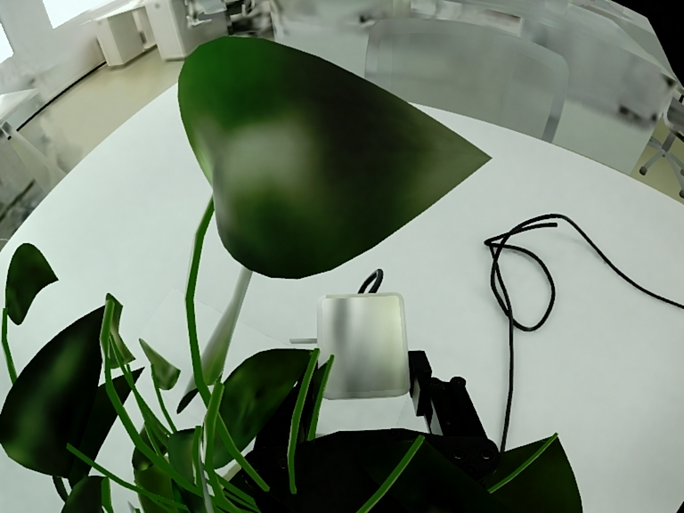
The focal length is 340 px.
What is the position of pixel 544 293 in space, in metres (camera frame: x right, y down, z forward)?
(0.237, 0.043, 0.349)

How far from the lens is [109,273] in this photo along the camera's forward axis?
39.6 centimetres

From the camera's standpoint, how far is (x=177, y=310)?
35.9cm

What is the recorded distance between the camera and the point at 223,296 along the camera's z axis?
370 millimetres

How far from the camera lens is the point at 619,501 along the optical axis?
0.20 meters

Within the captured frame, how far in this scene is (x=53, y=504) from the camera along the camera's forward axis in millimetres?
210

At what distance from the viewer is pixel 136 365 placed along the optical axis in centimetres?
31.8

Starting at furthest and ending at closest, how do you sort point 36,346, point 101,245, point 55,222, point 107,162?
point 107,162, point 55,222, point 101,245, point 36,346

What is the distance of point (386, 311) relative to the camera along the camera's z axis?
0.17 m

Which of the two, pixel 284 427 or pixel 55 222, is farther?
pixel 55 222

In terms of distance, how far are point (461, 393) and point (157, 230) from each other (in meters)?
0.45

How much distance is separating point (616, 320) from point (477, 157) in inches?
17.54

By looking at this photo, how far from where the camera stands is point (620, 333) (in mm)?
307

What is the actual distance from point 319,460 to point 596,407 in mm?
332

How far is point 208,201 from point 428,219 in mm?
380

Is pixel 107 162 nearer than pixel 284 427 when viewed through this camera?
No

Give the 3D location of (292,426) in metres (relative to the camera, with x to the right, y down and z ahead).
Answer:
(-0.013, 0.044, 0.081)
